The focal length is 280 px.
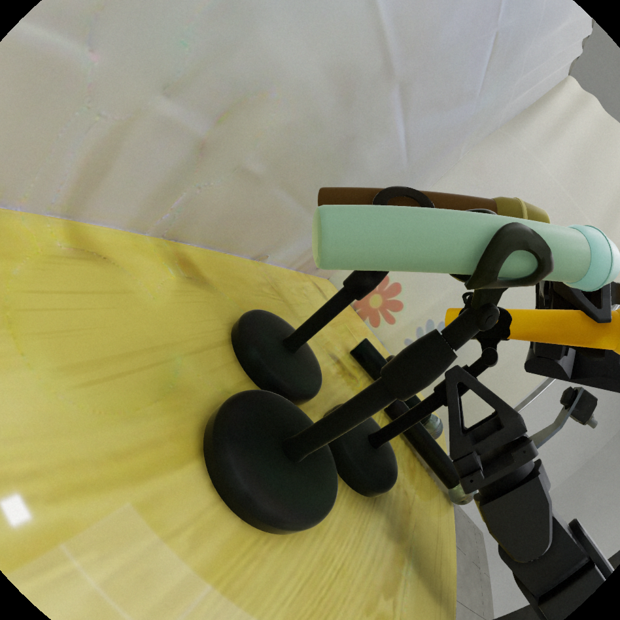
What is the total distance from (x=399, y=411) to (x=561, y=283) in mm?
285

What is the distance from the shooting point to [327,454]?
19.7cm

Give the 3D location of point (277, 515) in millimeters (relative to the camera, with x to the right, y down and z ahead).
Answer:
(-18, 115, 126)

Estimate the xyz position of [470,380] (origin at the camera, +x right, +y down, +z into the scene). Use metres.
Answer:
(0.139, 0.061, 0.209)

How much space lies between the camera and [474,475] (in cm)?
15.8

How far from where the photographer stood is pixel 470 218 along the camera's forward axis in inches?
3.68

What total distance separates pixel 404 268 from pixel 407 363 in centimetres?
5.7

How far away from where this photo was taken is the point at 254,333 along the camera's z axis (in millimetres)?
246

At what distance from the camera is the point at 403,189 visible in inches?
8.13

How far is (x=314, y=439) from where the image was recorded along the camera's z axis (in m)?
0.16

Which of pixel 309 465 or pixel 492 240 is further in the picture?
pixel 309 465

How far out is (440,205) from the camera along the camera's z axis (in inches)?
7.94

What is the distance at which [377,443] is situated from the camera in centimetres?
25.2

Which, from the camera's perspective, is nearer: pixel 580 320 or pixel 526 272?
pixel 526 272

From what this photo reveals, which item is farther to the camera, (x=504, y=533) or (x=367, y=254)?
(x=504, y=533)

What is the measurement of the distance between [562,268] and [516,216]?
10.7 centimetres

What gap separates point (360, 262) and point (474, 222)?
1.98 inches
